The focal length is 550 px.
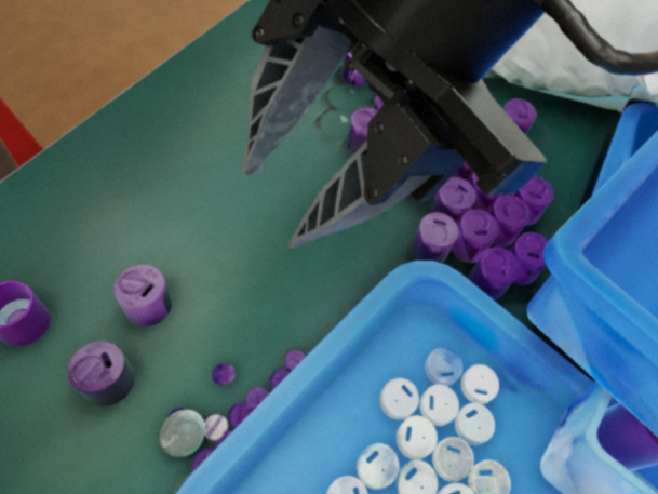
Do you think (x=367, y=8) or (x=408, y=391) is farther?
(x=408, y=391)

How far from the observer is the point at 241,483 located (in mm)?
314

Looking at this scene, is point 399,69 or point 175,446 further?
point 175,446

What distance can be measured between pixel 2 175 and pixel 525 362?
0.412 meters

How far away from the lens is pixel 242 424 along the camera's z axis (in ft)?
0.995

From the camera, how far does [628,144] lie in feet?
1.388

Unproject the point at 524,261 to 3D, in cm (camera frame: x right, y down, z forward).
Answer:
(13.4, 1.0, 36.4)

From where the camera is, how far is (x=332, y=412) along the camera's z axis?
335 mm

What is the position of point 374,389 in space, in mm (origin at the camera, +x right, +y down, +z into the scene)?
(29, 87, 343)

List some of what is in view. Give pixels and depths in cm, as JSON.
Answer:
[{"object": "standing purple cap", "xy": [515, 212], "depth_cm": 38.2}, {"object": "white insert", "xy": [441, 417], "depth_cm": 33.0}]

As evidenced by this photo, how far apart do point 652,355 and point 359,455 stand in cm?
17.4

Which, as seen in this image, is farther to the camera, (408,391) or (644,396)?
(408,391)

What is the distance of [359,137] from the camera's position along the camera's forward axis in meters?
0.411

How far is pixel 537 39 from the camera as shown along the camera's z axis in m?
0.437

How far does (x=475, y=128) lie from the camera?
16.4 cm

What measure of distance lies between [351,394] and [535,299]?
0.129m

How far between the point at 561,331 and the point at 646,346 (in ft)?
0.164

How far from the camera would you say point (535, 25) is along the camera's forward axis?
1.418 ft
